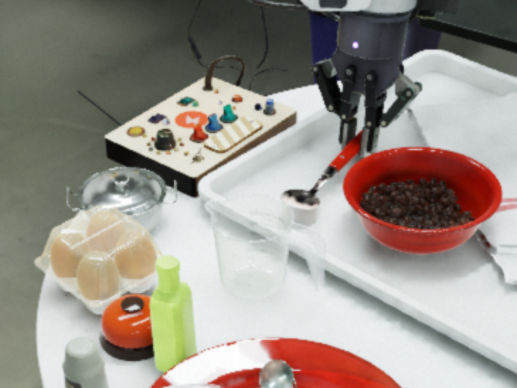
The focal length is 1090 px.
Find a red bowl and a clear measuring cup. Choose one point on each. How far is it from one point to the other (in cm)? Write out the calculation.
Red bowl: at (480, 183), depth ≈ 116.8 cm
Clear measuring cup: at (258, 223), depth ≈ 113.1 cm
Offset across the image ≈ 24.6 cm
Depth offset = 116.8 - 113.1 = 3.7 cm
Distance = √(offset across the image² + depth offset²) = √(24.6² + 3.7²) = 24.9 cm
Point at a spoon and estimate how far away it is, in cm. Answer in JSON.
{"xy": [340, 160], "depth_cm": 125.4}
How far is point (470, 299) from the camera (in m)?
1.09
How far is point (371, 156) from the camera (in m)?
1.20
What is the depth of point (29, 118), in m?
2.90
